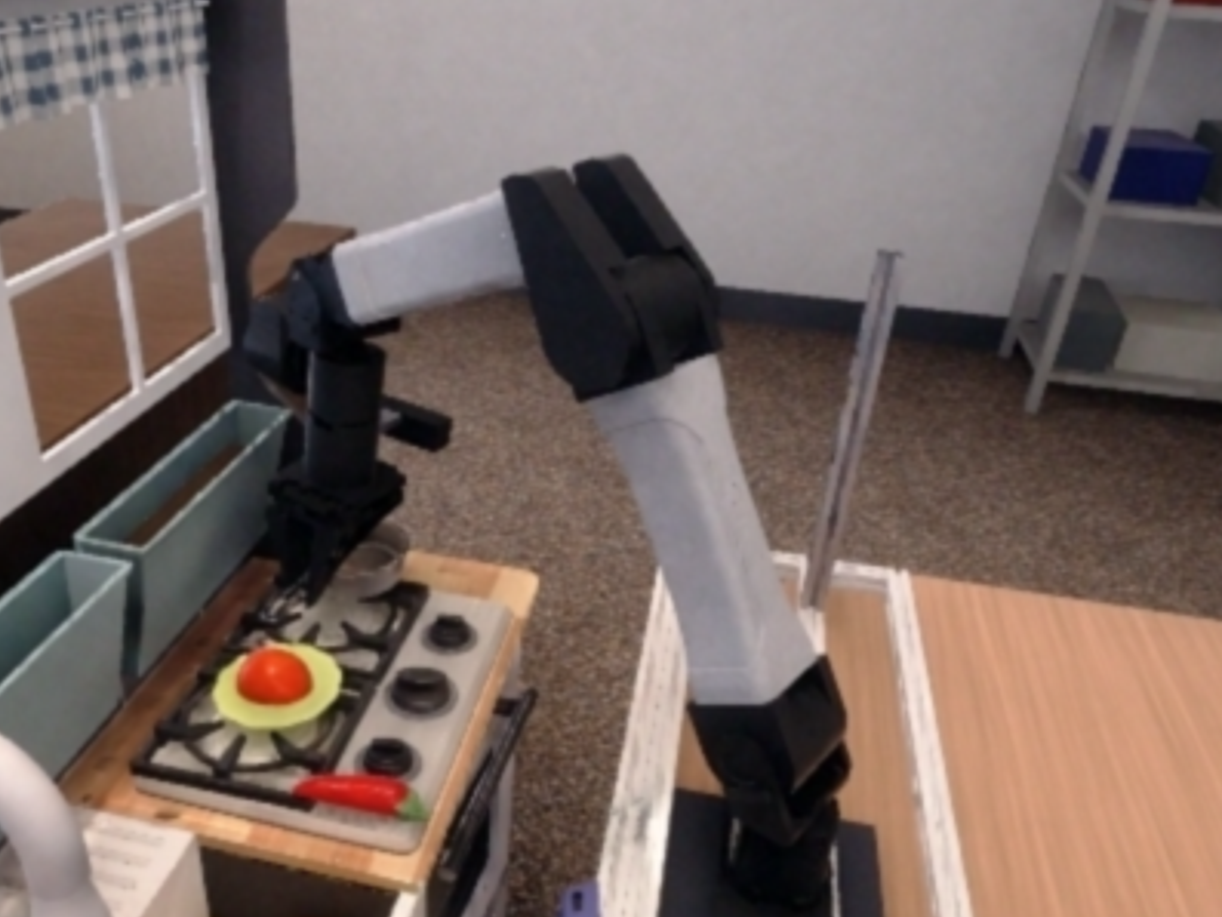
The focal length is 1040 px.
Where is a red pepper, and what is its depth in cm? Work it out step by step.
Position in the image: (337, 789)
Edges: (304, 778), (421, 804)
Span in the image = sqrt((421 - 304)**2 + (804 - 778)**2) = 120 px
Physical span ~ 8.2 cm
Distance from the camera = focal length * physical span / span in the image = 1040 * 8.2 / 120 = 71.1 cm
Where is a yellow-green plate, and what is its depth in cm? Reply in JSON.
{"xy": [238, 706], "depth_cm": 77.0}
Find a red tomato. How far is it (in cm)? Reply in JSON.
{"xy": [272, 687], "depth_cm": 76.4}
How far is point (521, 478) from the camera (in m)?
2.29
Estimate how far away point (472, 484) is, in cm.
225.7
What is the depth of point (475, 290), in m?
0.64
